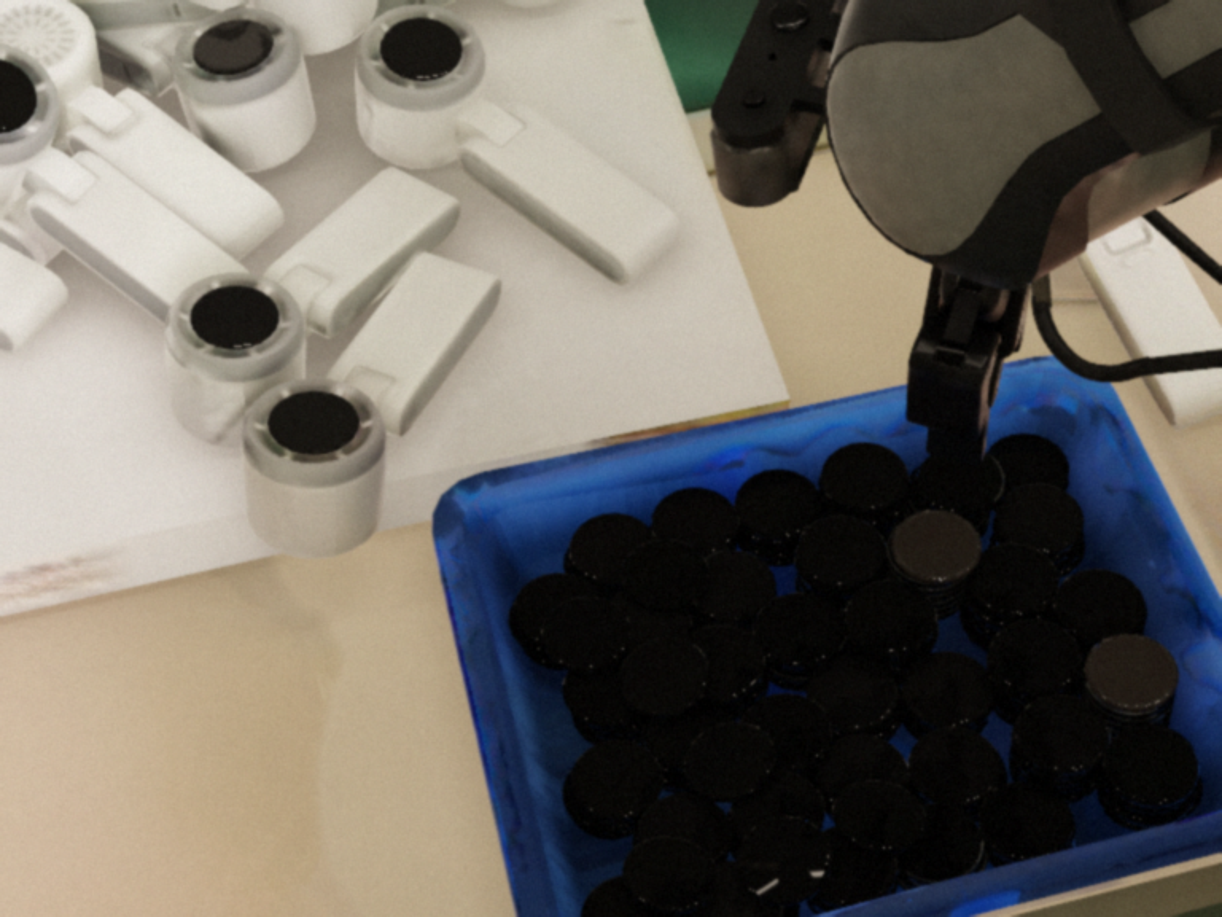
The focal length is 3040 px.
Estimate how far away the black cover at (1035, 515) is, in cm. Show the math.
Actual size: about 3.6 cm
Edge pixels: (999, 503), (1081, 531)
Size in pixels = sqrt((1081 - 999)^2 + (531 - 503)^2) = 87 px
Depth = focal length * actual size / size in pixels = 3040 * 3.6 / 87 = 125.8 cm
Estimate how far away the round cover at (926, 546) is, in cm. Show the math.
Actual size: about 3.7 cm
Edge pixels: (891, 546), (981, 546)
Size in pixels = 981 - 891 = 90 px
Depth = focal length * actual size / size in pixels = 3040 * 3.7 / 90 = 125.0 cm
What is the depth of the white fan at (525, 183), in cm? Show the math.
Actual size: about 16.7 cm
Edge pixels: (362, 33), (631, 281)
Size in pixels = sqrt((631 - 362)^2 + (281 - 33)^2) = 366 px
Depth = focal length * actual size / size in pixels = 3040 * 16.7 / 366 = 138.7 cm
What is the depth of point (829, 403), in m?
1.293
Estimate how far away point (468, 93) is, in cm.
135.6
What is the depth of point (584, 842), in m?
1.207
